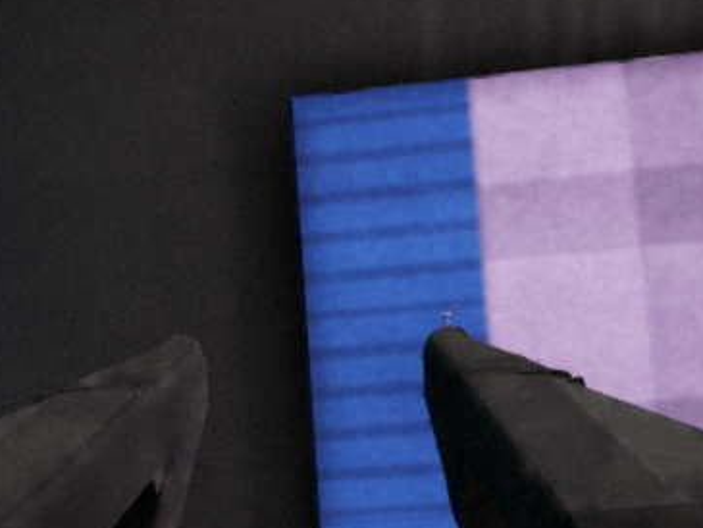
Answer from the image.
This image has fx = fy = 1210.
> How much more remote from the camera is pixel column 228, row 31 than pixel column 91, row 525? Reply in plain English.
11.8 centimeters more distance.
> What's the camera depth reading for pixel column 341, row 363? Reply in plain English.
21.3 centimeters or so.
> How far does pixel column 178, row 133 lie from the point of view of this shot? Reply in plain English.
It's 23.4 centimeters away.
